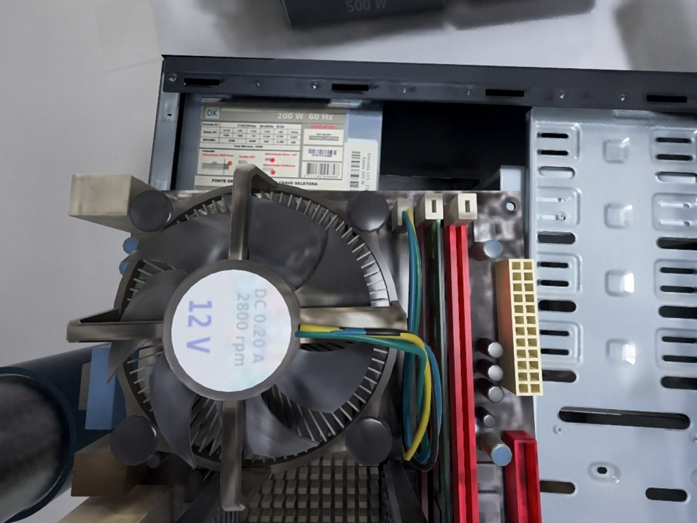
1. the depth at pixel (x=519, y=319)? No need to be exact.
5 inches.
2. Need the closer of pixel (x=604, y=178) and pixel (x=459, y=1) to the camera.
Pixel (x=604, y=178).
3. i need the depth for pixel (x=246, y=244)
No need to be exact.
3 inches.
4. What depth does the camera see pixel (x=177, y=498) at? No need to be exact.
5 inches.
